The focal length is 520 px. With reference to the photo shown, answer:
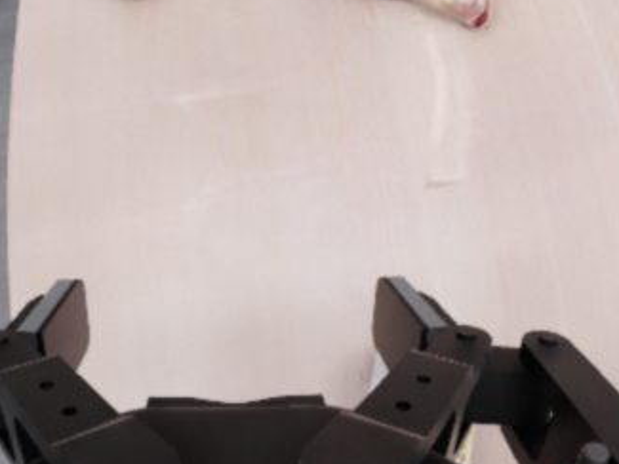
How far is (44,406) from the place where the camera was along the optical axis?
0.067 m

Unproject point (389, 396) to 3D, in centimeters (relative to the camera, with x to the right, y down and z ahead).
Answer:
(1.3, 2.6, 7.7)

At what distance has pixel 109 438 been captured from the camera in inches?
2.32

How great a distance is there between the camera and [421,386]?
0.080 metres

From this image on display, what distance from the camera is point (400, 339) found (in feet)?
0.423

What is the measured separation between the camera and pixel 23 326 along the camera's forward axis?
102 millimetres

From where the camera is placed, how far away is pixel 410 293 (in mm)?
135

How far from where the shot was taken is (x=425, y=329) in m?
0.115

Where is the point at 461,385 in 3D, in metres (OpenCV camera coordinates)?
(0.026, 0.026, 0.082)

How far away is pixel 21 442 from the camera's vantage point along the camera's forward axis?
7.5 cm

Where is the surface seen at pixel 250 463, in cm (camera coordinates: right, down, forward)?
(-0.8, 3.3, 6.9)

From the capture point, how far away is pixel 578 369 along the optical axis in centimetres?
9.3
